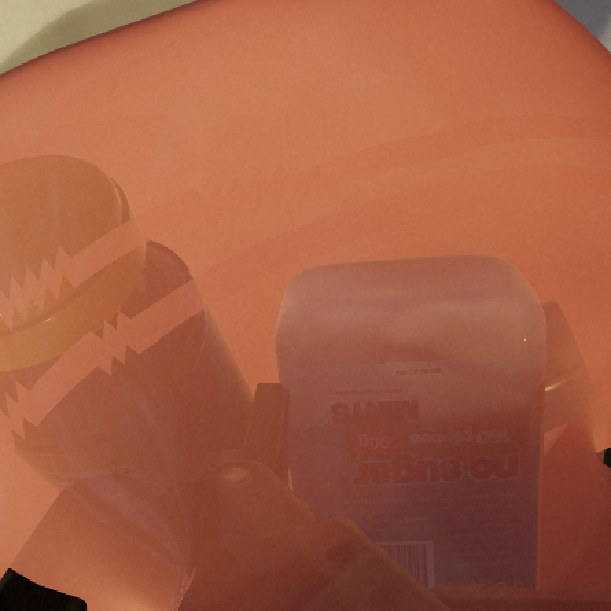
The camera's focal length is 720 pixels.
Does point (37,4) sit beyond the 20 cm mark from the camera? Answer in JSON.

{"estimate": false}

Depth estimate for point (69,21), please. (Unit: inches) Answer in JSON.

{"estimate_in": 4.9}

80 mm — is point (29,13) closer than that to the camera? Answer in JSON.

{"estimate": false}

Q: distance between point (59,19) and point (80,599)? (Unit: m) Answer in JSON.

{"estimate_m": 0.093}

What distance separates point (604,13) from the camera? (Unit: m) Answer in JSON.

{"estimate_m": 0.142}

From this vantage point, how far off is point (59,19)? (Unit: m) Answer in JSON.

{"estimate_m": 0.124}

